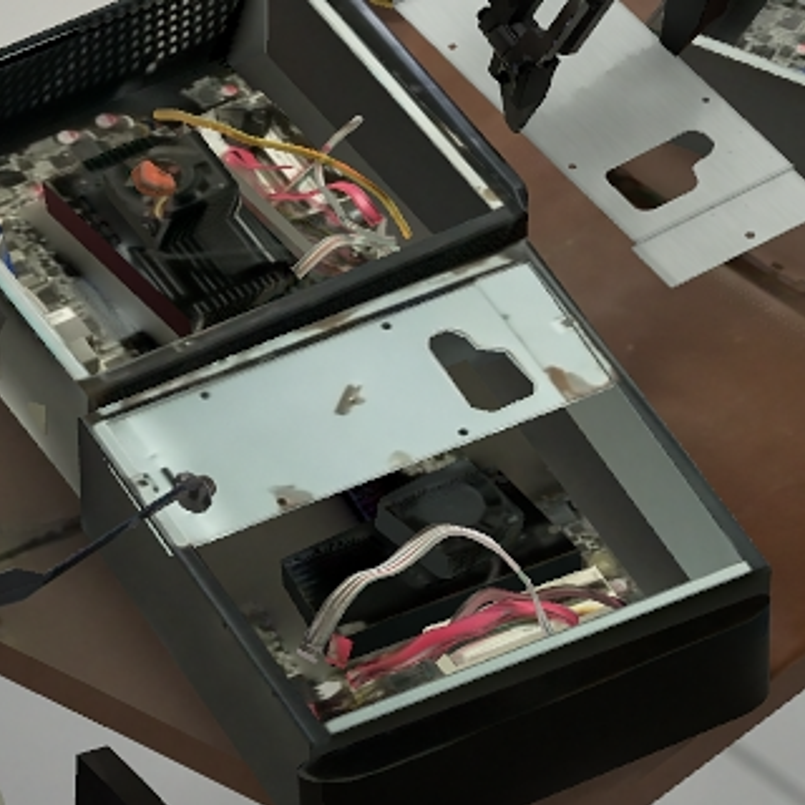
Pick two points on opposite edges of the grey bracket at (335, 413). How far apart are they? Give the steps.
Real size ≈ 18.3 cm
Edge pixels: (149, 485), (569, 324)
Size in the image = √((569 - 149)² + (485 - 324)²) = 450 px
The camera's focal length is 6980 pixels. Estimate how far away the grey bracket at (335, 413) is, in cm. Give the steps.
Distance = focal length × real size / size in the image = 6980 × 18.3 / 450 = 283.9 cm
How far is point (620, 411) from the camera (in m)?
2.71
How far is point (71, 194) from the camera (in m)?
2.81
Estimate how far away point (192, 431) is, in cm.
267.4
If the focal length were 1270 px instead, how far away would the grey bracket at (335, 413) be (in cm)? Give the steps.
Distance = focal length × real size / size in the image = 1270 × 18.3 / 450 = 51.6 cm
